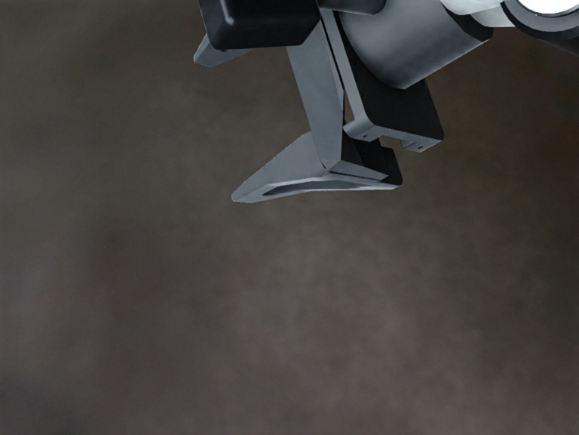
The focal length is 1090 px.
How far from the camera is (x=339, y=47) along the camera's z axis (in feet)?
1.55

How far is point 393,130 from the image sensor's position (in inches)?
18.75

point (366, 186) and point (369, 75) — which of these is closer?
point (369, 75)

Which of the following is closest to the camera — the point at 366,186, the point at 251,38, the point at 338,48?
the point at 251,38

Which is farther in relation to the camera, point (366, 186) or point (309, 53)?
point (366, 186)

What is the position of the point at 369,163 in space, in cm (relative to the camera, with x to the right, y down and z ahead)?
(3.6, -2.4, 49.4)

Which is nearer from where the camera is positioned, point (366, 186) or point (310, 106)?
point (310, 106)

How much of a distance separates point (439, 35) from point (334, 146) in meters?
0.07

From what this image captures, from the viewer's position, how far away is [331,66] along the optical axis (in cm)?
47.6

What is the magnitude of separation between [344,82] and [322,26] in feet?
0.09

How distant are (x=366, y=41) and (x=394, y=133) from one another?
0.138 ft

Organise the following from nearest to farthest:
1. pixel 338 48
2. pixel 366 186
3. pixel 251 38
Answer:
pixel 251 38 < pixel 338 48 < pixel 366 186

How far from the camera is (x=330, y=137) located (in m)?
0.47

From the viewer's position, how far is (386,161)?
0.51 m

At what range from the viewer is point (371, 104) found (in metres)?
0.47

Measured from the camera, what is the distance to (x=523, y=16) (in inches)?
16.81

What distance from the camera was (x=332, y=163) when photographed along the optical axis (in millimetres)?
471

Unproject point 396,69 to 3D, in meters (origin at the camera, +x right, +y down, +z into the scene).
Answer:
(0.047, -0.065, 0.479)

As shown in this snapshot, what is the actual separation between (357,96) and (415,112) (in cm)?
4.4

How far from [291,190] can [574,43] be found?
0.541 ft

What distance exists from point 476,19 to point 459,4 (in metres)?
0.03

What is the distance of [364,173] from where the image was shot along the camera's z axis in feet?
1.61

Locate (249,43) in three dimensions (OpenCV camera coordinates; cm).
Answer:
(-1.6, -6.8, 42.7)
